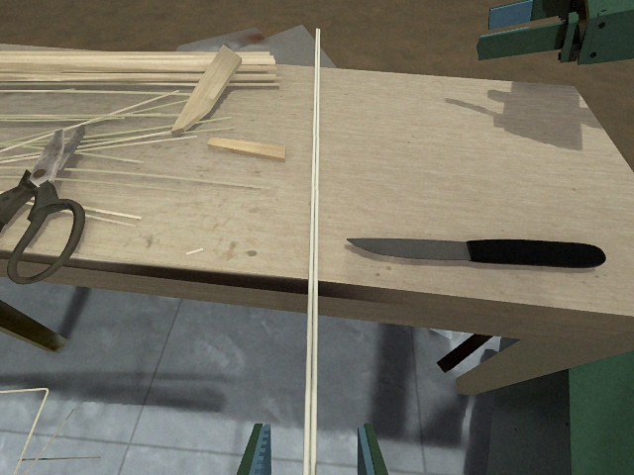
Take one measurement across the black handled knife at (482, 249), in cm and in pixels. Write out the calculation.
Real size: about 20.8 cm
Edge pixels: (350, 242), (606, 257)
Size in pixels = sqrt((606 - 350)^2 + (257 - 242)^2) = 256 px
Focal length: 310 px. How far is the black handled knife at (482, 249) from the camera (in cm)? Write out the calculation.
Distance from the camera = focal length * real size / size in pixels = 310 * 20.8 / 256 = 25.2 cm
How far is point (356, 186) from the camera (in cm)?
31.3
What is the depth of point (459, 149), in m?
0.348
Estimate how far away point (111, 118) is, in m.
0.363
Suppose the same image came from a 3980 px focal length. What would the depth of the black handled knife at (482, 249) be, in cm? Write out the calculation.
Distance from the camera = focal length * real size / size in pixels = 3980 * 20.8 / 256 = 323.4 cm
